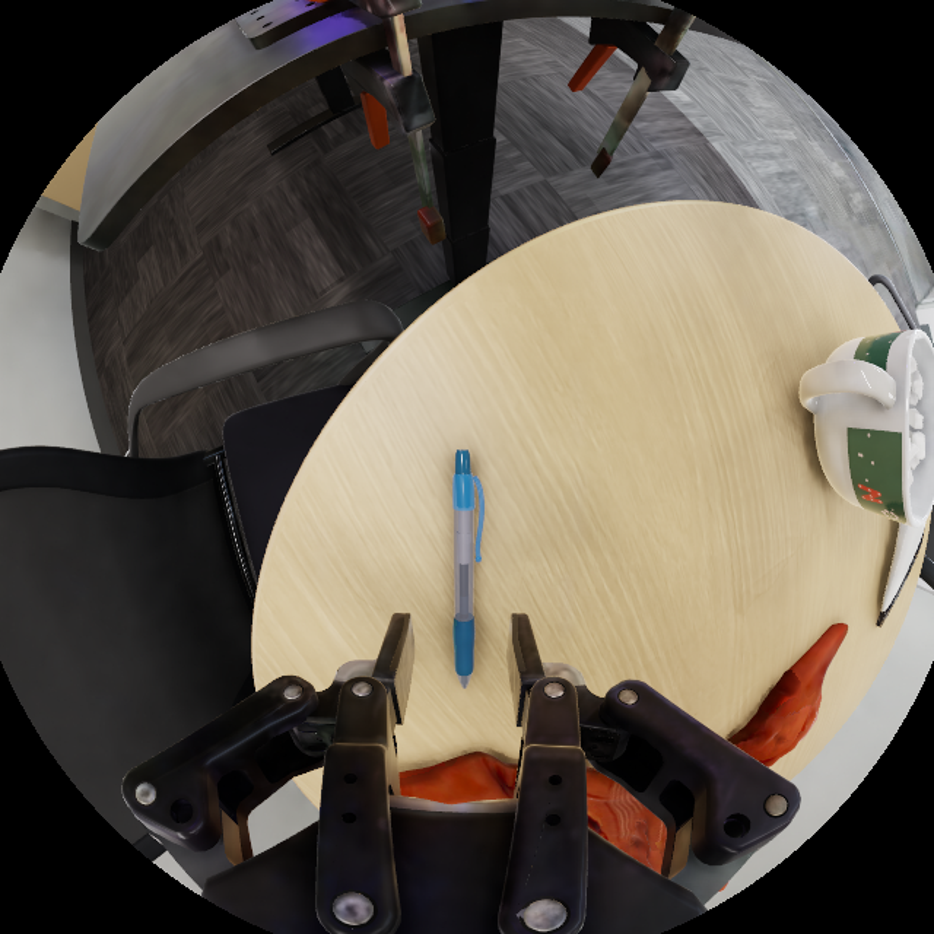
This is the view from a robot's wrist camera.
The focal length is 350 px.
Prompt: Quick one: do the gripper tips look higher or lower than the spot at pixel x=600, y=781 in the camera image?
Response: Higher

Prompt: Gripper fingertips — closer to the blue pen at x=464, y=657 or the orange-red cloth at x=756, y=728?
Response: The blue pen

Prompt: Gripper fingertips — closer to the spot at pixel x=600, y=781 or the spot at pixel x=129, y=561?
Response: The spot at pixel x=600, y=781

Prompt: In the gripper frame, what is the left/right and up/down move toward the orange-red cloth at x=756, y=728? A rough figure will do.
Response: Right 27 centimeters; down 18 centimeters

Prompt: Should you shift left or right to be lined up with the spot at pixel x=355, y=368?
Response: Left

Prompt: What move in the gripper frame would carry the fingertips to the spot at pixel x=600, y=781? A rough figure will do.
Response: Right 10 centimeters; down 16 centimeters; forward 2 centimeters

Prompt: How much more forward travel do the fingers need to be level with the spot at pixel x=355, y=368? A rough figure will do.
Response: 29 centimeters

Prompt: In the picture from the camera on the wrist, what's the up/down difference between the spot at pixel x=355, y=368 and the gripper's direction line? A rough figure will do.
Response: Up 14 centimeters

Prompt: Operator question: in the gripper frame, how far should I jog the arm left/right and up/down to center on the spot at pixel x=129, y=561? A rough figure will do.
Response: Left 37 centimeters; down 6 centimeters

